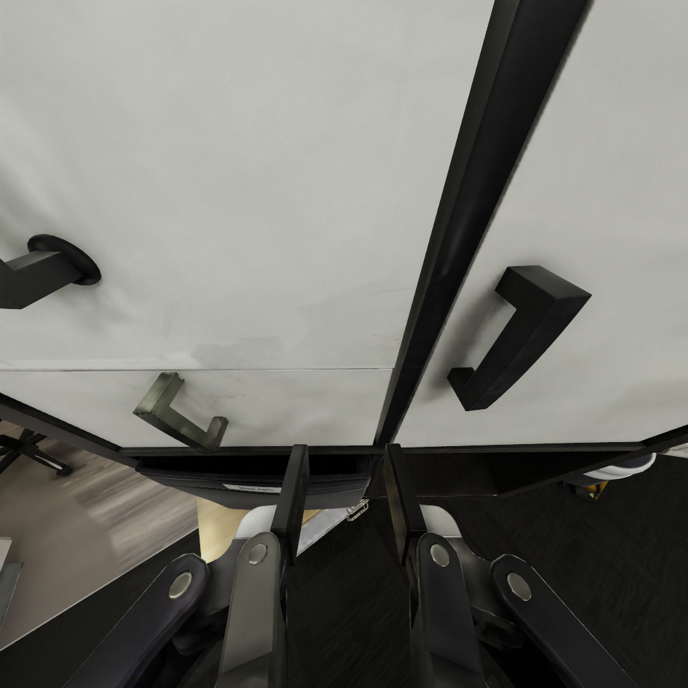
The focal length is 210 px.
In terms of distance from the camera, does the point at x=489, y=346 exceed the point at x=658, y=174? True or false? True.
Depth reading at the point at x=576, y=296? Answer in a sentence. I'd say 7.6 centimeters.
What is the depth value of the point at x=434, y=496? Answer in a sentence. That's 52.6 centimeters.
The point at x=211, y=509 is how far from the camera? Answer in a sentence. The camera is 53.4 centimeters from the point at x=211, y=509.
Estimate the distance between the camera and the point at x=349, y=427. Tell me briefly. Maybe 23.0 centimeters.
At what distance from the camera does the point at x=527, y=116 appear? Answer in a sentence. The depth is 6.2 centimeters.
